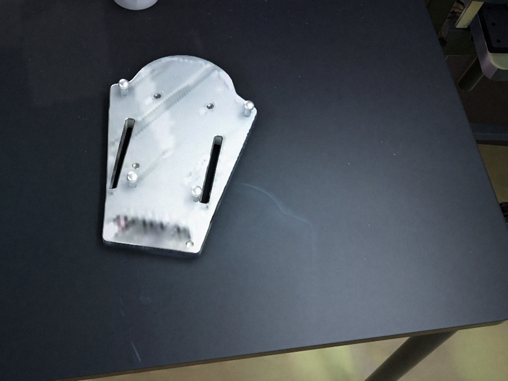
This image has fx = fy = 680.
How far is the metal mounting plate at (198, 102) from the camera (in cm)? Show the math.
True size ≈ 15.9 cm
Edge pixels: (107, 145), (237, 163)
Size in pixels = √((237 - 107)² + (163 - 145)²) = 131 px
Depth = focal length · true size / size in pixels = 680 · 15.9 / 131 = 82.5 cm
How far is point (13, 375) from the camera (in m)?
0.713
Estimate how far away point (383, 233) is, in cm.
82.8
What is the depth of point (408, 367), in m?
1.116
